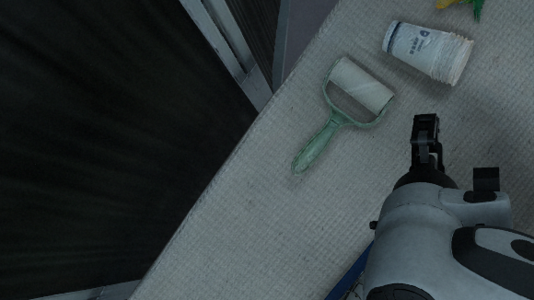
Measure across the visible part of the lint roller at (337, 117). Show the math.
Physical size: about 19.4 cm
Edge pixels: (295, 175), (369, 74)
Apparent size = sqrt((369 - 295)^2 + (175 - 74)^2) = 125 px
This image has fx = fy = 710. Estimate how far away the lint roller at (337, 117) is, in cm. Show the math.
Distance from the camera = focal length * physical size / apparent size = 710 * 19.4 / 125 = 110.2 cm
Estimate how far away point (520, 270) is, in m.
0.595
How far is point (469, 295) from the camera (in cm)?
59.1
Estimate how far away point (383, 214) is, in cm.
70.8
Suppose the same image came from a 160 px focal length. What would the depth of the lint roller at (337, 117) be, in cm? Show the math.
Distance from the camera = focal length * physical size / apparent size = 160 * 19.4 / 125 = 24.8 cm
